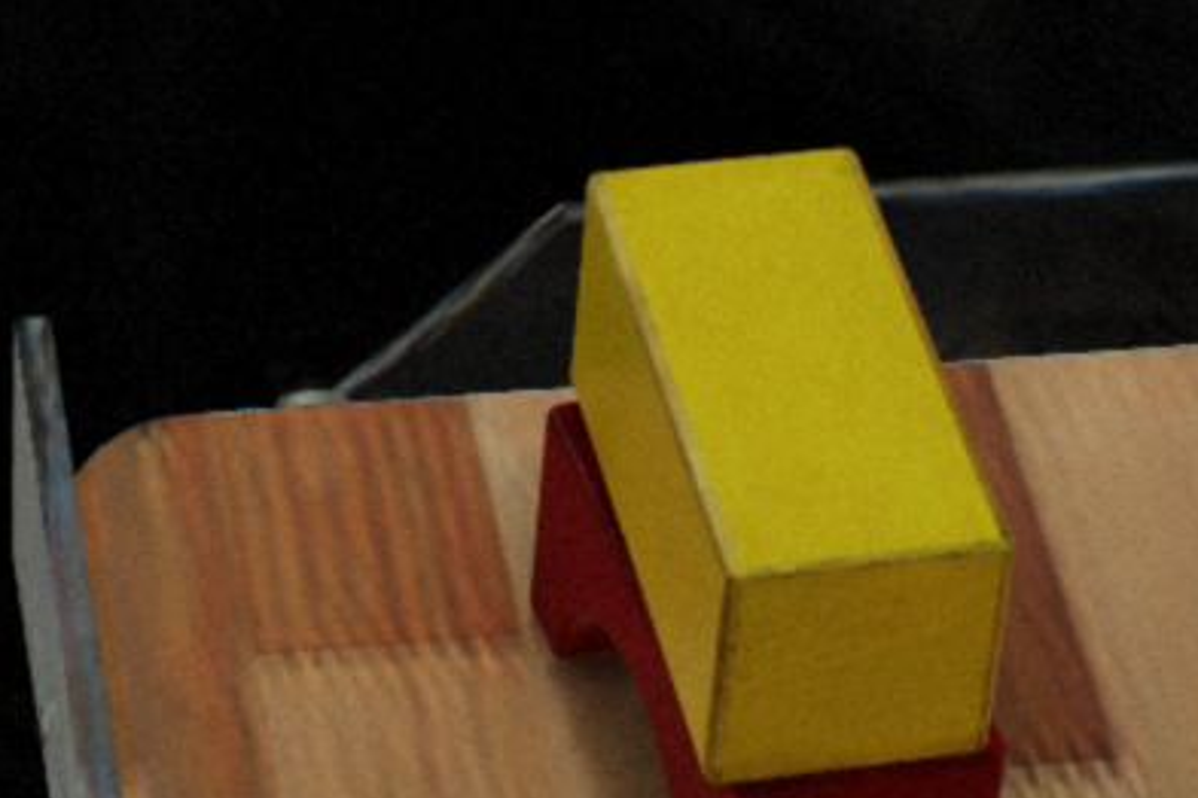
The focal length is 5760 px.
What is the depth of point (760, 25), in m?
0.793
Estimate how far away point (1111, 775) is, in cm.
61.0
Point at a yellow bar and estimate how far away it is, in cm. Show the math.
Position in the image: (876, 635)
Edge pixels: (692, 162), (893, 761)
Size in pixels = √((893 - 692)² + (761 - 162)²) = 632 px
Physical size ≈ 6.6 cm
Distance = focal length × physical size / size in pixels = 5760 × 6.6 / 632 = 60.2 cm
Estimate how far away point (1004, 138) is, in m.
0.814
